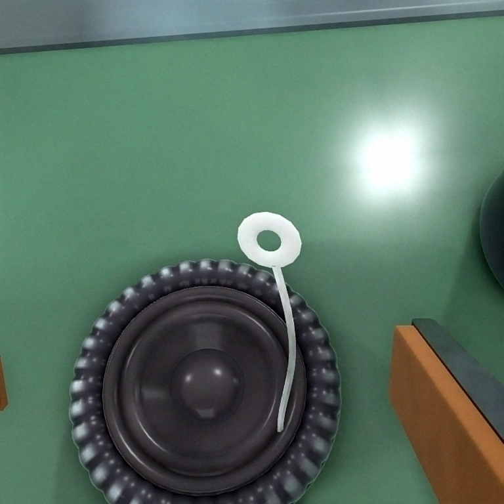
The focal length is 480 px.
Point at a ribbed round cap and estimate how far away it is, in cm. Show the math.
Location: (225, 348)
Edges: (77, 357), (337, 357)
Apparent size = 337 - 77 = 260 px
Real size ≈ 5.7 cm
Depth = focal length * real size / apparent size = 480 * 5.7 / 260 = 10.5 cm
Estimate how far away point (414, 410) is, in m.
0.071
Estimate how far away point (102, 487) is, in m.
0.096
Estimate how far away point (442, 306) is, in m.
0.135
